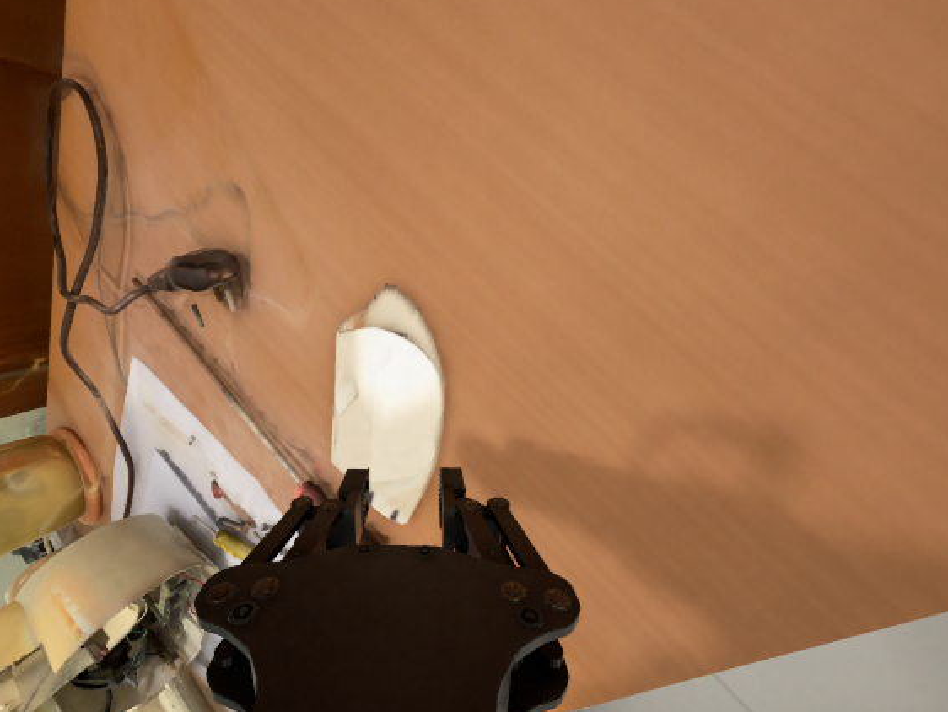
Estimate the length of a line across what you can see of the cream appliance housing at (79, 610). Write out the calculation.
Physical span ≈ 21.9 cm
Edges: (41, 558), (145, 700)
Span in pixels = √((145 − 41)² + (700 − 558)²) = 176 px
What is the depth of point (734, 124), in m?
0.142
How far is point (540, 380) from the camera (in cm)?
20.3
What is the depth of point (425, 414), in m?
0.234
